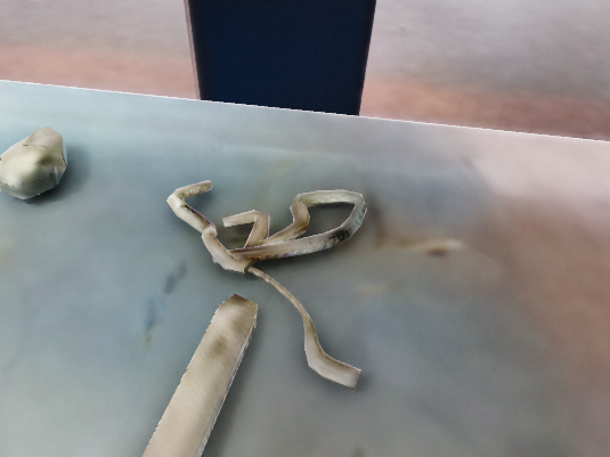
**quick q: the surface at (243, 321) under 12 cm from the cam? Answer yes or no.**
no

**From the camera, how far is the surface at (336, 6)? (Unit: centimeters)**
42.7 cm

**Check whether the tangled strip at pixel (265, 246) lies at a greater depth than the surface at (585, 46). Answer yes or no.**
no

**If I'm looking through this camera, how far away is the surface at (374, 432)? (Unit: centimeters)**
13.5 cm

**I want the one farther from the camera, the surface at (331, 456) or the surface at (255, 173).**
the surface at (255, 173)

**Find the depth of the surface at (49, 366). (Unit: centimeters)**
14.4 cm

